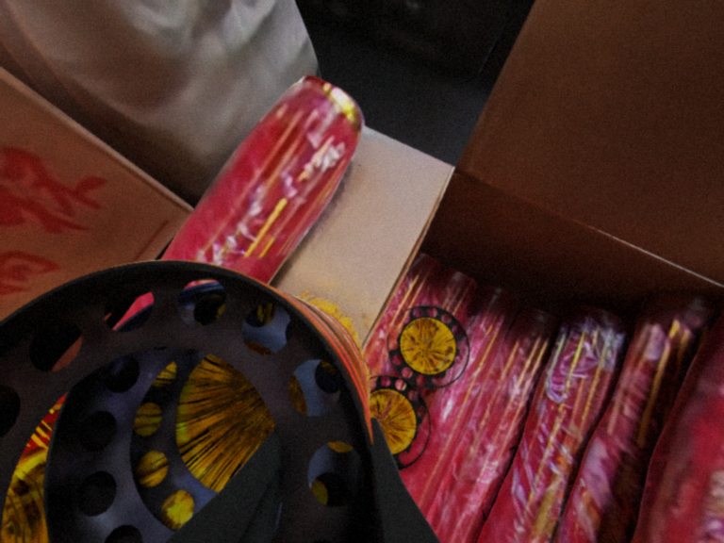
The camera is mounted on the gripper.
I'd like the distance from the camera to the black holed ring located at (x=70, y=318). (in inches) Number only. 4.0
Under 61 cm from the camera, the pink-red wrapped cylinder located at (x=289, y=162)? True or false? true
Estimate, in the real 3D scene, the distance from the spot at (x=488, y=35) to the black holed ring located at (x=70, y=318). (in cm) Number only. 169.6
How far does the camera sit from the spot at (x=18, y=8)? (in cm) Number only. 18.7
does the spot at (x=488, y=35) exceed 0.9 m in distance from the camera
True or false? true
